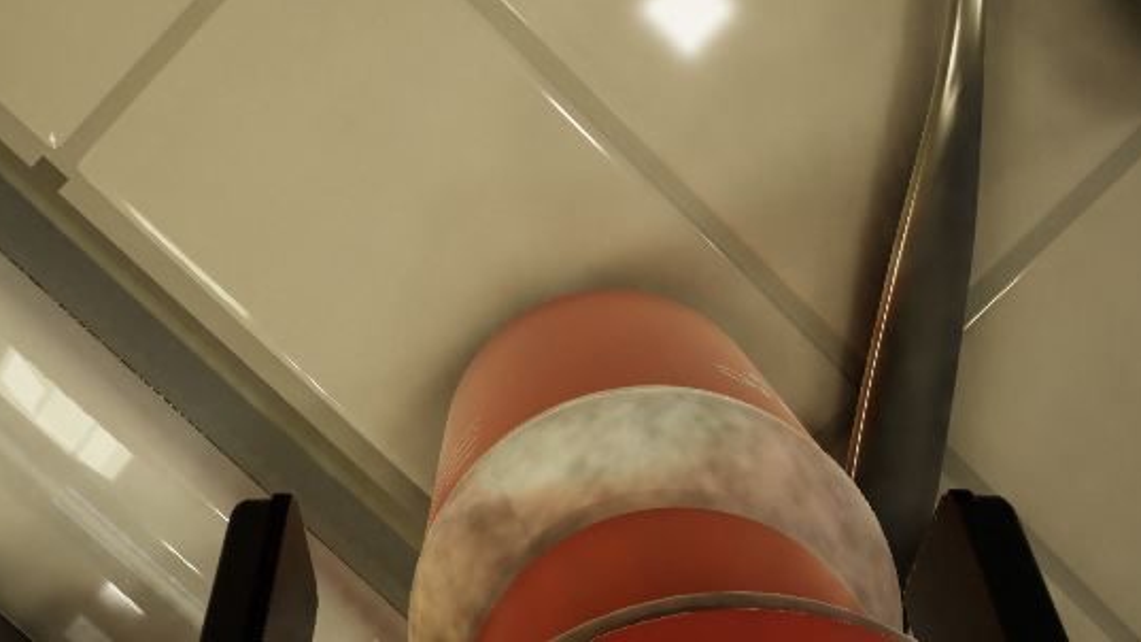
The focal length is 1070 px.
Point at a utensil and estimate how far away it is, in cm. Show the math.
Location: (893, 394)
Opposite edges: (896, 231), (974, 244)
Size in pixels = sqrt((974 - 896)^2 + (244 - 231)^2) = 79 px
Real size ≈ 1.1 cm
Distance = focal length * real size / size in pixels = 1070 * 1.1 / 79 = 14.9 cm
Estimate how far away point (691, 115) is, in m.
0.150
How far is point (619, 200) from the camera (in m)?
0.151
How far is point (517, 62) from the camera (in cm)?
14.9
